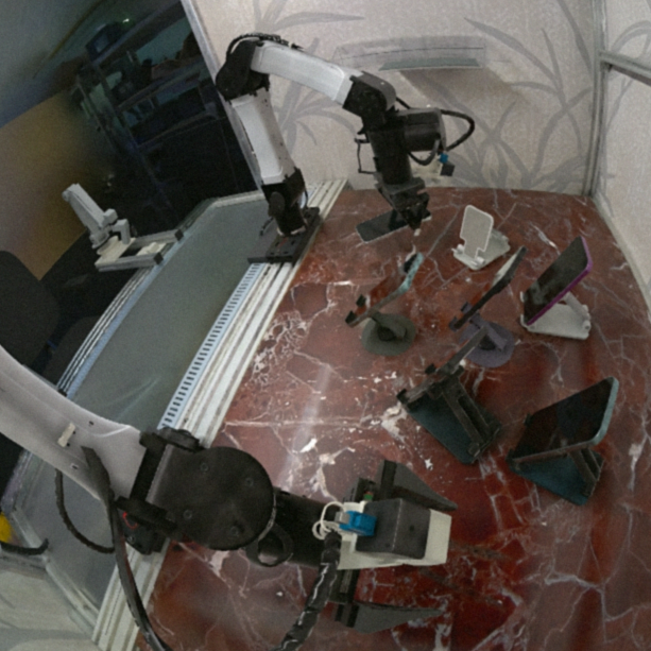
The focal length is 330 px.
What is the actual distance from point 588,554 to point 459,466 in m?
0.21

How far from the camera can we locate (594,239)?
51.2 cm

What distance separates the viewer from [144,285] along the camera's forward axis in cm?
85.4

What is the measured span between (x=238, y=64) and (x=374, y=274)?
0.46 m

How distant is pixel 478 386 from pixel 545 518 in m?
0.20

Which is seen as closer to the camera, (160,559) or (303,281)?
(160,559)

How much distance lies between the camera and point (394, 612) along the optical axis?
16.5 centimetres

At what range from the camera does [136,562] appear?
33.9cm

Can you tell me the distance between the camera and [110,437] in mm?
184

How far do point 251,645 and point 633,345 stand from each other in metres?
0.68

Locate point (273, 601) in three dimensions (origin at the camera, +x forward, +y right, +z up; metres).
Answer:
(0.284, -0.063, -0.325)

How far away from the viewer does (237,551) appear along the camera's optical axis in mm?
335

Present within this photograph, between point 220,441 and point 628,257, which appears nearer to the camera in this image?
point 220,441

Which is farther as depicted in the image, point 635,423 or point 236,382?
point 236,382

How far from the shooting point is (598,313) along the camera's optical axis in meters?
0.41

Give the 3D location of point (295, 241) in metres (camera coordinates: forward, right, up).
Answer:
(0.701, -0.066, 0.185)

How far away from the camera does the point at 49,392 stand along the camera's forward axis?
15.7cm
